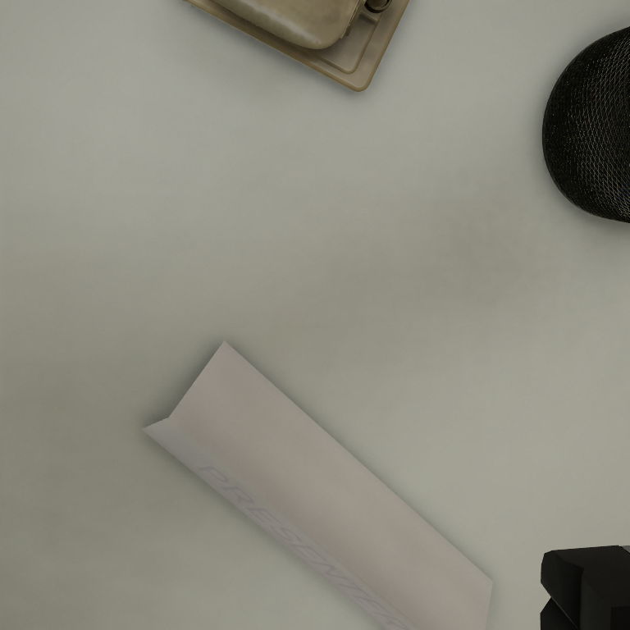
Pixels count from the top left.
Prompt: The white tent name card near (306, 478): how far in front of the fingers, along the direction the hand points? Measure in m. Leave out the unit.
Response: 0.198

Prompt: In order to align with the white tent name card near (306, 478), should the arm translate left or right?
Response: right

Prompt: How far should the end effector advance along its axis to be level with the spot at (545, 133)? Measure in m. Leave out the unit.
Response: 0.191

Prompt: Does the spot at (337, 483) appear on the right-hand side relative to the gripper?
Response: Yes

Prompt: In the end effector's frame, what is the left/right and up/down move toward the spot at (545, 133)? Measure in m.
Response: 0.126 right; 0.107 up

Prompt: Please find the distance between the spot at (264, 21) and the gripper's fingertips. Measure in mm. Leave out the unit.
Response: 204

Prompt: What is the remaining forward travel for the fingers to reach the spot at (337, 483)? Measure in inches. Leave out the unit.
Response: 8.2

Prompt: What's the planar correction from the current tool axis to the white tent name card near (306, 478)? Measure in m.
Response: 0.019 right; 0.052 down

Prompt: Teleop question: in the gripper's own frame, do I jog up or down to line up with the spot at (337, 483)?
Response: down

